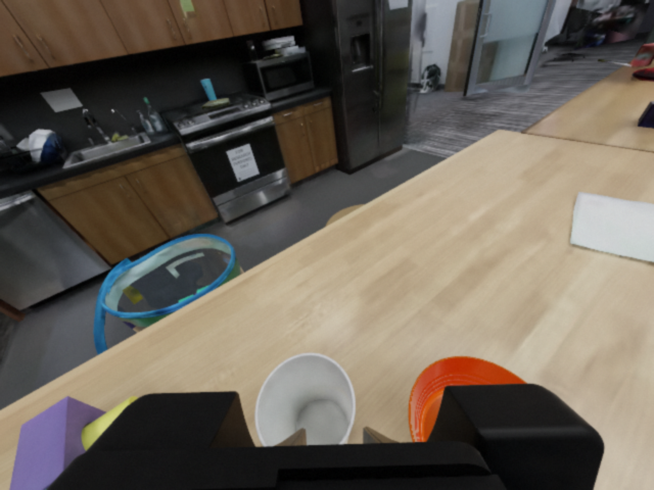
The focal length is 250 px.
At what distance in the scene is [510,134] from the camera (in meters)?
0.73

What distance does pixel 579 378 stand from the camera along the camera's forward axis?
0.26 metres

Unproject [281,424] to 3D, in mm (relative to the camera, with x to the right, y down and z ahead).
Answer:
(-42, 166, 229)

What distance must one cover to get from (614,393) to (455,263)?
0.677 ft

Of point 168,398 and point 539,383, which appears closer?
point 168,398

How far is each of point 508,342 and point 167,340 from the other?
458mm

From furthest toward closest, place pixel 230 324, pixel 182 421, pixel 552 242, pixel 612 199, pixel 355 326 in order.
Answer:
pixel 612 199
pixel 552 242
pixel 230 324
pixel 355 326
pixel 182 421

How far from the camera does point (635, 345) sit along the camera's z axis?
273 millimetres

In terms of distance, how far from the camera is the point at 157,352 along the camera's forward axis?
35.1 centimetres

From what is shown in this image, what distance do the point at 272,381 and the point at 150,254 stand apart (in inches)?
23.14

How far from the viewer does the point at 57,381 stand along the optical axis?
1.116 feet

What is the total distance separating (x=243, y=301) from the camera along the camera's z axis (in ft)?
1.31

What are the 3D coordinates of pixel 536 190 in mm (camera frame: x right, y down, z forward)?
(431, -112, 508)

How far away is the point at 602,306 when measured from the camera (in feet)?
1.02

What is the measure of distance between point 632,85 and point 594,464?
4.818 feet

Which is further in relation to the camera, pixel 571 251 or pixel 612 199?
pixel 612 199

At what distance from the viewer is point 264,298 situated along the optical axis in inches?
15.63
